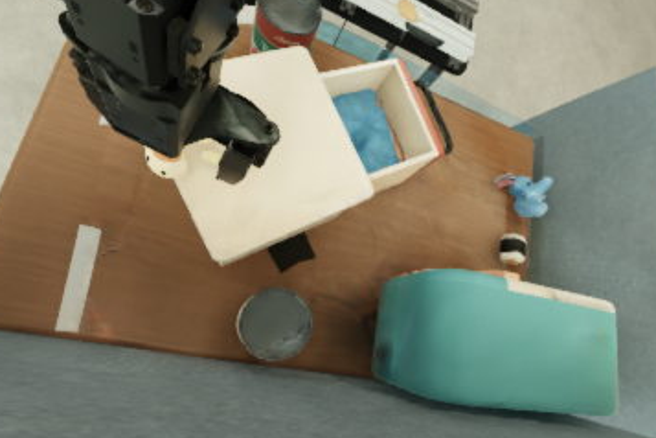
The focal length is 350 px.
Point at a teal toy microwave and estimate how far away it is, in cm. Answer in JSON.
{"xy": [491, 334], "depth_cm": 27.9}
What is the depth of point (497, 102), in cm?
148.6
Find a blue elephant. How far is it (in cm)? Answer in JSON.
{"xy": [524, 197], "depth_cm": 48.5}
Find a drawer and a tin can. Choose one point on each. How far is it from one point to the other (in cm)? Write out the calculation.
Drawer: pixel (405, 103), depth: about 37.7 cm
Tin can: pixel (283, 311), depth: about 31.6 cm
Gap in the image plane: about 24.5 cm
Depth gap = 37.7 - 31.6 = 6.1 cm
Total distance = sqrt(gap in the image plane^2 + depth gap^2) = sqrt(24.5^2 + 6.1^2) = 25.2 cm
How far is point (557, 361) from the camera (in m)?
0.297
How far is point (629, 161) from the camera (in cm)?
46.4
